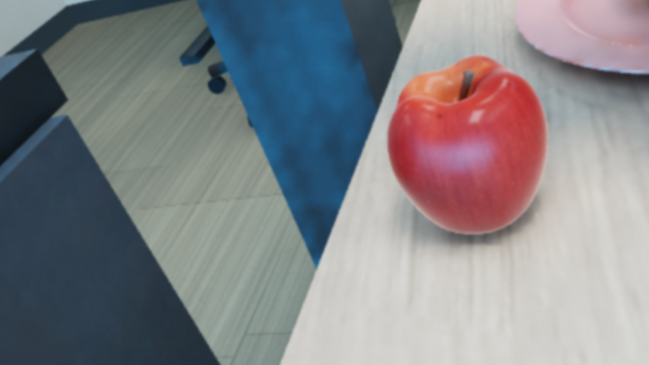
1. Need the farther of the spot at pixel (571,48) and the red apple at (497,122) from the camera. Answer in a sentence.
Of the spot at pixel (571,48) and the red apple at (497,122), the more remote from the camera is the spot at pixel (571,48).
2. By what amount is the spot at pixel (260,128) deeper than the spot at pixel (555,177)? Answer in a sentence.
Seen from the camera, the spot at pixel (260,128) lies further off than the spot at pixel (555,177) by about 40.0 cm.
3. Is the spot at pixel (77,205) nearer than 10 cm to the camera or not?
No.
4. How much distance separates the camera from the spot at pixel (59,333)? Answer in a sentence.
The image puts the spot at pixel (59,333) at a depth of 30.2 cm.
5. The spot at pixel (30,313) is how far from the camera? Answer in a sentence.
From where the picture was taken, the spot at pixel (30,313) is about 28.9 cm away.
6. What's the distance from my viewpoint to the spot at pixel (63,166)? Answer in a sentence.
The spot at pixel (63,166) lies at roughly 31.4 cm from the camera.
7. Please give distance of the spot at pixel (63,166) from the red apple at (497,122). Answer in a sentence.
Measured point to point, the spot at pixel (63,166) and the red apple at (497,122) are 18.8 cm apart.
